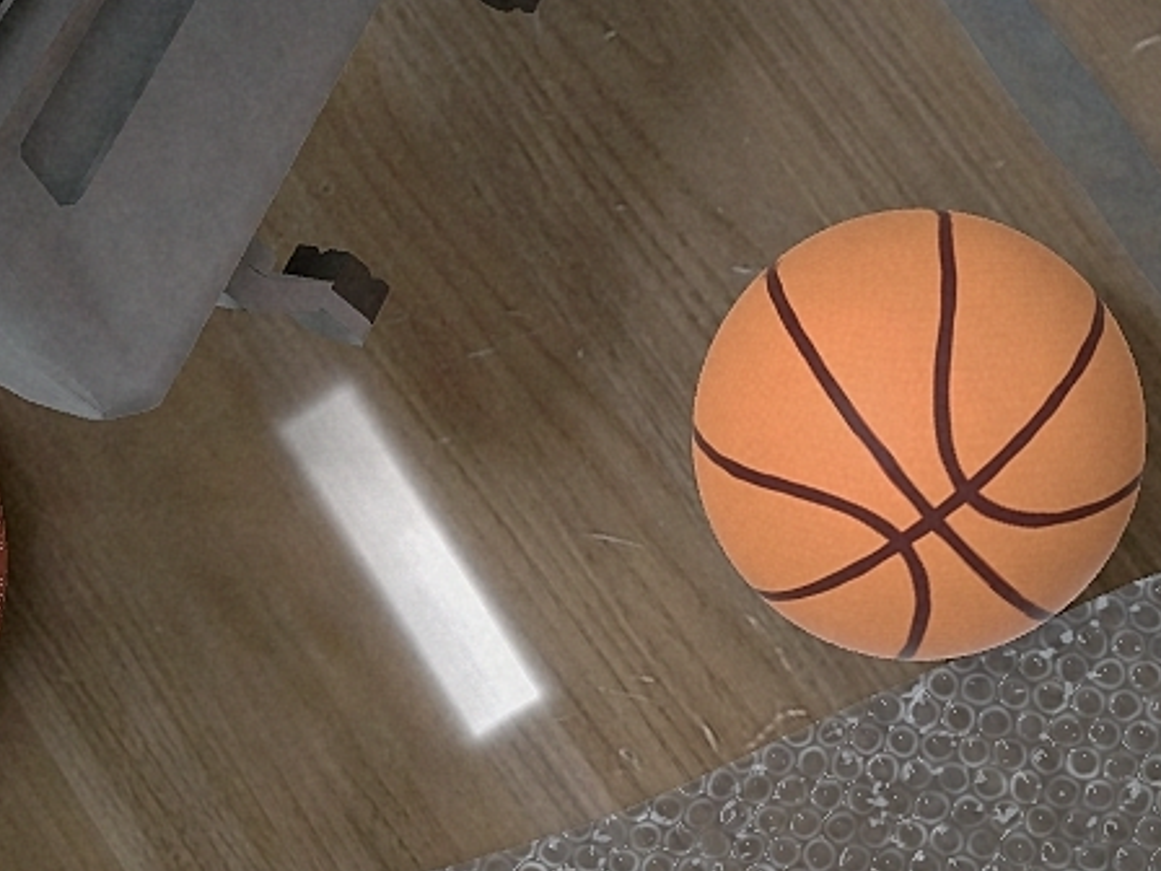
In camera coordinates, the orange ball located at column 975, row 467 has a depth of 0.432 metres.
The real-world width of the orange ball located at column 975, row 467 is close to 0.111 metres.
